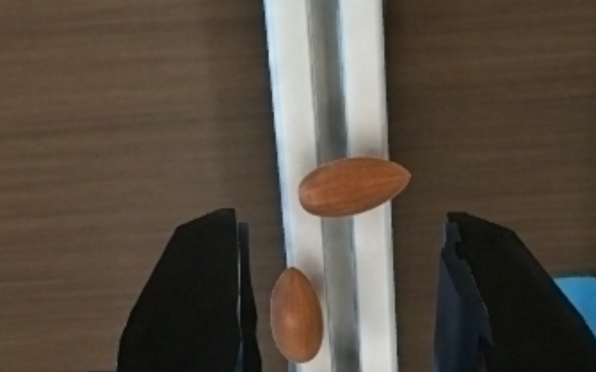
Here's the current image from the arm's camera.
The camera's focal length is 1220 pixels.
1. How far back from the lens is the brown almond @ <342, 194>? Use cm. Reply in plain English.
Along the camera's viewing axis, the brown almond @ <342, 194> is 21.1 centimeters out.
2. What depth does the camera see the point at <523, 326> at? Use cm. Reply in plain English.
In this image, the depth of the point at <523, 326> is roughly 16.2 centimeters.
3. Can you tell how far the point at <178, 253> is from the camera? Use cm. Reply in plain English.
The camera is separated from the point at <178, 253> by 17.5 centimeters.
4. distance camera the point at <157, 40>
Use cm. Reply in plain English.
In camera coordinates, the point at <157, 40> has a depth of 22.8 centimeters.
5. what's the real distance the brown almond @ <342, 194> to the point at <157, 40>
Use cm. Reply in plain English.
Measured point to point, the brown almond @ <342, 194> and the point at <157, 40> are 4.8 centimeters apart.
